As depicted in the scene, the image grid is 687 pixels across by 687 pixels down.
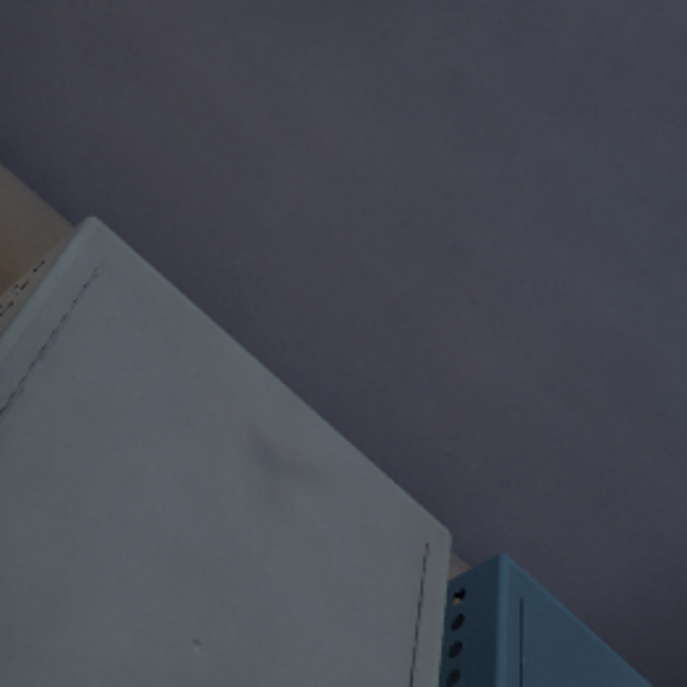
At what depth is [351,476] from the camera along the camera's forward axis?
42.9 cm

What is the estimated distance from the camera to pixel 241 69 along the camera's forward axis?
0.505m

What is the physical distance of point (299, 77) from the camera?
50.4 cm

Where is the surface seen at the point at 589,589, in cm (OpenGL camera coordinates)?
(13.4, -13.5, -63.3)

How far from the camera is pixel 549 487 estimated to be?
601mm

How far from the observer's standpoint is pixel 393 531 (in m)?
0.428

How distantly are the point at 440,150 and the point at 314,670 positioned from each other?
0.252m

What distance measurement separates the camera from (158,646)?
311mm

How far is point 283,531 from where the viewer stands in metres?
0.380

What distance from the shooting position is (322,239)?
0.544 metres

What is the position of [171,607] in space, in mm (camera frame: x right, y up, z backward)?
(-49, -74, -323)

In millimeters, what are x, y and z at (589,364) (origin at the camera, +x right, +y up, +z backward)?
(119, -10, -560)

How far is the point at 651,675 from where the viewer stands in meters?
0.658
